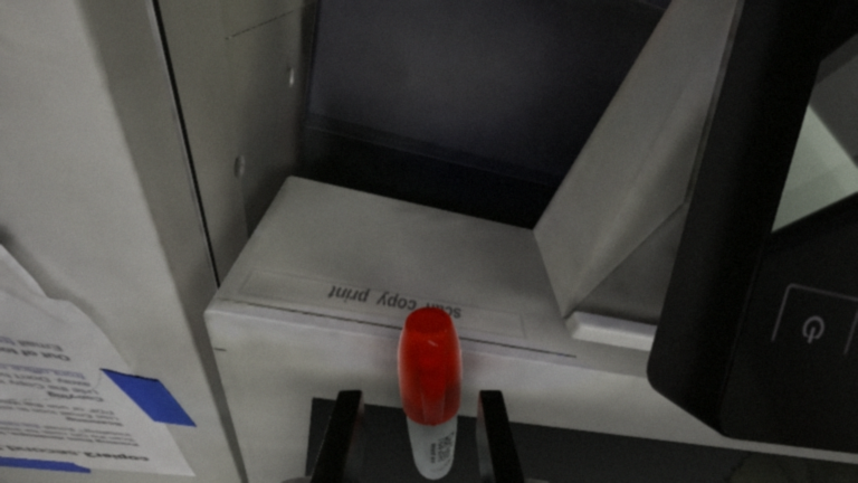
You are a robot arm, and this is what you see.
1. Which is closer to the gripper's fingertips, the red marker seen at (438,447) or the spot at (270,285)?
The red marker seen at (438,447).
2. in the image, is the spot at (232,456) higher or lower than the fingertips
Lower.
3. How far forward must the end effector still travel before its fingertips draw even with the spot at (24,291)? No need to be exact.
3 centimeters.
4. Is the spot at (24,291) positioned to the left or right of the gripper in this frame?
Left.
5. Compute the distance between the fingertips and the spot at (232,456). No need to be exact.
22 centimeters.
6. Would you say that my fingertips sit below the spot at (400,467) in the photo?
No.
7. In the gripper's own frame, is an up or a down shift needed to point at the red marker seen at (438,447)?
Down.
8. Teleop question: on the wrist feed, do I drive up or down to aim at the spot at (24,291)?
Up.
